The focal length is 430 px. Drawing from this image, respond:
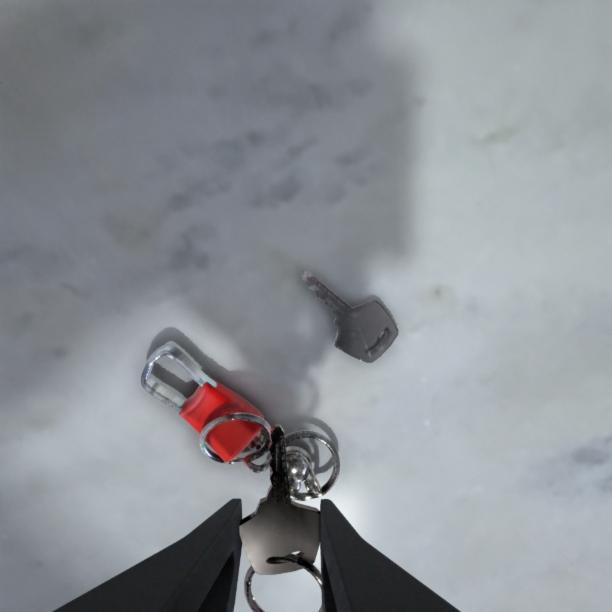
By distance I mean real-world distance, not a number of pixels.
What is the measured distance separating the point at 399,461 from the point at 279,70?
16.1 cm

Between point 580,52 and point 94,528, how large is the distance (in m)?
0.271

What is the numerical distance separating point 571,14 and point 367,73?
2.98 inches

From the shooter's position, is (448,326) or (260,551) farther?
(448,326)

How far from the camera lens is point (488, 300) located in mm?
172

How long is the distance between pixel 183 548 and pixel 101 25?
0.172 m

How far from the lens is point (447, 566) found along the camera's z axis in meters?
0.191

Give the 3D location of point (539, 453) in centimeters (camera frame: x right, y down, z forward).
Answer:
(9.8, 6.2, 18.3)

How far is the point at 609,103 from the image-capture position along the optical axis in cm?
16.1

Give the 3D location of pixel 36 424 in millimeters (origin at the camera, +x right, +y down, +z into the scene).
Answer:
(-112, 49, 180)

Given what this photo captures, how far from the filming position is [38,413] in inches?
7.05

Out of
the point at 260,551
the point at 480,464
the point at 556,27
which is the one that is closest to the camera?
the point at 260,551

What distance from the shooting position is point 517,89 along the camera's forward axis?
0.524 ft

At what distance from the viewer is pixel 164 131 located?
0.162 meters

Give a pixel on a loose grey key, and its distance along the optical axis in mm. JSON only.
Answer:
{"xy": [366, 327], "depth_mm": 171}

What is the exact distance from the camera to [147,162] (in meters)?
0.163

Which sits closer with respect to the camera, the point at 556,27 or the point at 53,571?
the point at 556,27

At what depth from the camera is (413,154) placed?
16.3 cm
